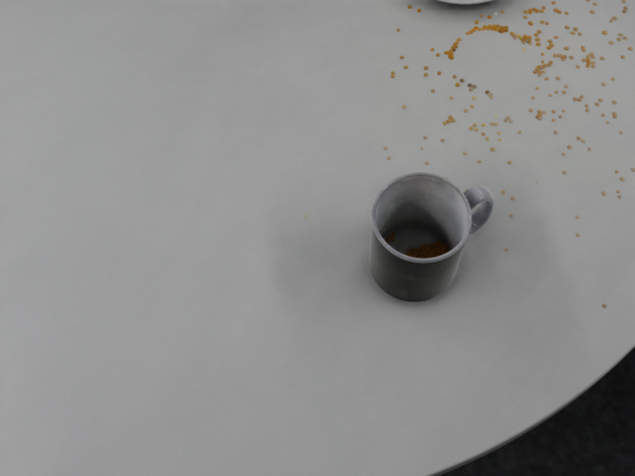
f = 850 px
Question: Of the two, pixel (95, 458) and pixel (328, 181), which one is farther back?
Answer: Measured from the camera, the farther of pixel (95, 458) and pixel (328, 181) is pixel (328, 181).

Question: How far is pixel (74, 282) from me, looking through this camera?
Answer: The distance between the lens and pixel (74, 282) is 83.9 centimeters.

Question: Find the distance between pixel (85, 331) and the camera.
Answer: The depth of pixel (85, 331) is 81.7 centimeters.

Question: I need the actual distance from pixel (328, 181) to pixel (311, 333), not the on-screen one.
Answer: The segment joining pixel (328, 181) and pixel (311, 333) has a length of 16.7 centimeters.

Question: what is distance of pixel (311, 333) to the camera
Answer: Measured from the camera, pixel (311, 333) is 81.1 centimeters away.

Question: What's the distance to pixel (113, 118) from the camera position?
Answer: The range from the camera to pixel (113, 118) is 92.2 centimeters.

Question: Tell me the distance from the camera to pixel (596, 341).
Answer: The distance from the camera to pixel (596, 341) comes out to 80.1 centimeters.

